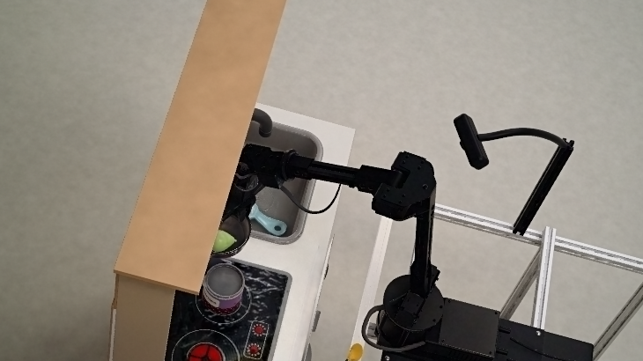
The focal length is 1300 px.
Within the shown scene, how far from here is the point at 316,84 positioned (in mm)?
3279

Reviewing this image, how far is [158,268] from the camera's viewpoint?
166.3 cm

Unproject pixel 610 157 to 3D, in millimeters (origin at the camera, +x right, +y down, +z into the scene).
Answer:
(739, -60, 3312)

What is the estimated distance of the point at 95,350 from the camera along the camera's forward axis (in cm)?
278.8

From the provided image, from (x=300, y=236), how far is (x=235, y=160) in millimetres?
482

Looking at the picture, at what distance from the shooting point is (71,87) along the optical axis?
3.149 meters

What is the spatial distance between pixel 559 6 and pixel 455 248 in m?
0.871

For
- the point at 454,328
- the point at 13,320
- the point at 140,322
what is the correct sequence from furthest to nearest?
the point at 13,320, the point at 454,328, the point at 140,322

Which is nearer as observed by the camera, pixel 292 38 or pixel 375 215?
pixel 375 215

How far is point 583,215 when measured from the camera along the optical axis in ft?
10.495

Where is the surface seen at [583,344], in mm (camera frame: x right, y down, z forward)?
(524, 328, 2593)

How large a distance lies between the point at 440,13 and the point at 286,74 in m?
0.488

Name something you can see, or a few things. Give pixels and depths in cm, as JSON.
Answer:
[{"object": "light blue brush", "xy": [254, 212], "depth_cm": 230.0}]

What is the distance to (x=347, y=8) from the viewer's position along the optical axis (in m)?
3.435

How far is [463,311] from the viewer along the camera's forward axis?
6.946ft

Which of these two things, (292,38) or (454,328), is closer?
(454,328)

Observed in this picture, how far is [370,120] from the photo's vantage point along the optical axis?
10.654 ft

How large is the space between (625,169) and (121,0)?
1358 millimetres
